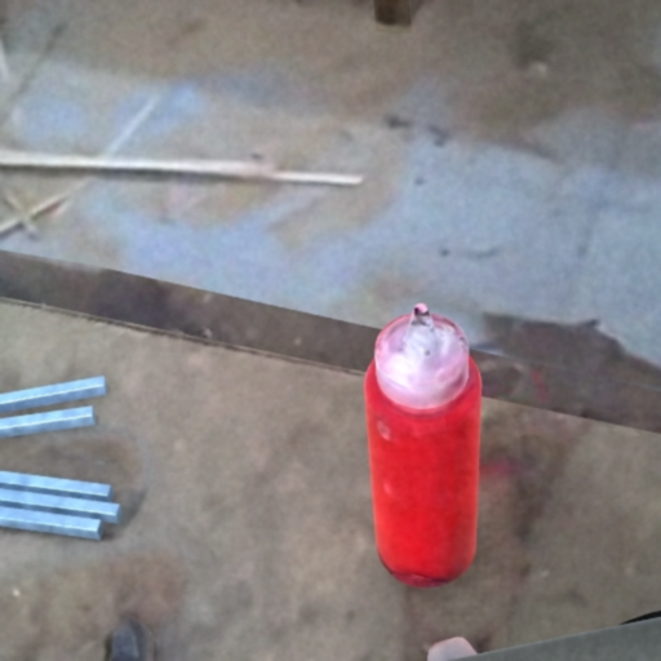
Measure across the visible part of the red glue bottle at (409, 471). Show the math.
True span: about 5.5 cm
Edges: (370, 472), (478, 470)
Span in pixels = sqrt((478 - 370)^2 + (472 - 470)^2) = 108 px
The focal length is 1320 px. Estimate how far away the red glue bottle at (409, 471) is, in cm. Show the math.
Distance = focal length * true span / span in pixels = 1320 * 5.5 / 108 = 67.2 cm
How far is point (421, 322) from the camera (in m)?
0.598
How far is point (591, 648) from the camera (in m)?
0.342
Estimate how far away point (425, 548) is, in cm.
70.5
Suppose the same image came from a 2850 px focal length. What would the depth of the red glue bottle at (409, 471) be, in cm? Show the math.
Distance = focal length * true span / span in pixels = 2850 * 5.5 / 108 = 145.1 cm
